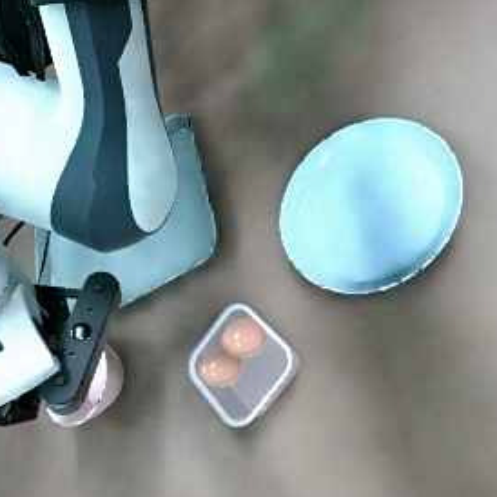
Judging by the image, how wide do you think the light blue plate is in cm? -> 18.7
Estimate the true distance between the light blue plate seen at (403, 202) and the egg seen at (214, 372). (in cm) -> 25.7
What distance is the light blue plate from the camera at in cm? -> 39.2
